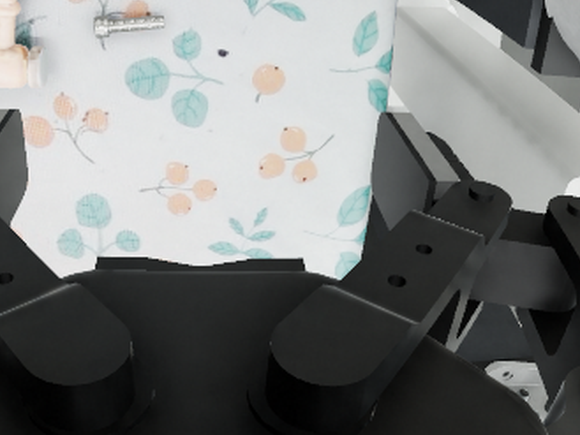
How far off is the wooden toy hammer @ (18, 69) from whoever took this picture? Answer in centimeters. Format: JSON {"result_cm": 40.0}
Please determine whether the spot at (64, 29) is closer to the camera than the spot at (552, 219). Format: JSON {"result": false}
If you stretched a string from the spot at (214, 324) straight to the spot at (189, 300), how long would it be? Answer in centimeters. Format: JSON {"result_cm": 0.6}
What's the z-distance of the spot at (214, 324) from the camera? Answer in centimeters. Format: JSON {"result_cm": 8.1}
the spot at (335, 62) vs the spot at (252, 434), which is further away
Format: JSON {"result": "spot at (335, 62)"}
